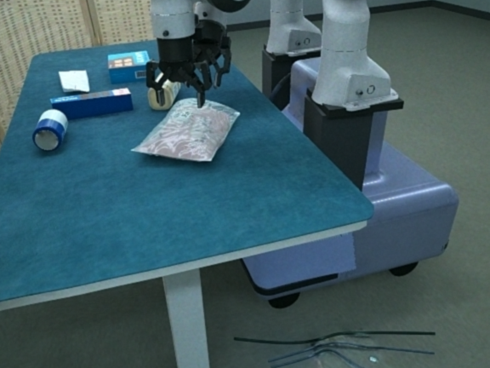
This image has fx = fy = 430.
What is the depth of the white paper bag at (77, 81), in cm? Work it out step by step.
Actual size ≈ 8.5 cm
Endpoints: (60, 81), (88, 81)
Size in the image = 88 - 60 = 28 px
Distance = focal length × actual size / size in the image = 430 × 8.5 / 28 = 130.5 cm
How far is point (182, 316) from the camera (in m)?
1.01
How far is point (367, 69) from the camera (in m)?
1.09
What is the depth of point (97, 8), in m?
1.89
